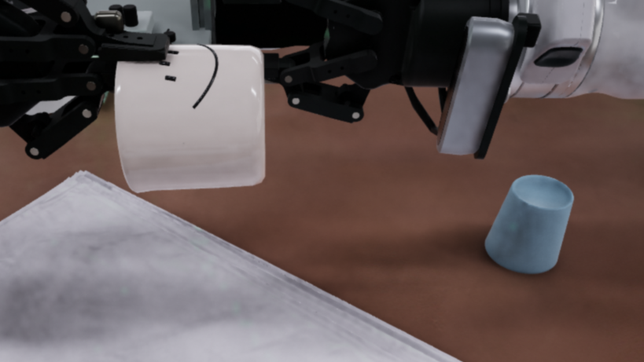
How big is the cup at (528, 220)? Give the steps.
Physical size ≈ 10.3 cm
Edges: (515, 271), (541, 175)
Size in the image = sqrt((541 - 515)^2 + (271 - 175)^2) = 99 px
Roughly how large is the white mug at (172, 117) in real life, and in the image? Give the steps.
Physical size ≈ 8.4 cm
Edges: (115, 121), (264, 112)
Size in the image = sqrt((264 - 115)^2 + (121 - 112)^2) = 149 px
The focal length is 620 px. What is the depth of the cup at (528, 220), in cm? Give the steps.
Distance from the camera = focal length * physical size / size in the image = 620 * 10.3 / 99 = 64.5 cm
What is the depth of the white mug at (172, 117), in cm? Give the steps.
Distance from the camera = focal length * physical size / size in the image = 620 * 8.4 / 149 = 35.0 cm
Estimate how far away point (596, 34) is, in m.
0.380
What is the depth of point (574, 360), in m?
0.564
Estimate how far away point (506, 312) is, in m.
0.608
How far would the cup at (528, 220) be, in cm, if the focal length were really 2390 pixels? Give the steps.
Distance from the camera = focal length * physical size / size in the image = 2390 * 10.3 / 99 = 248.7 cm
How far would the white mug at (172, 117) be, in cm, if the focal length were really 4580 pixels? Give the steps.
Distance from the camera = focal length * physical size / size in the image = 4580 * 8.4 / 149 = 258.2 cm
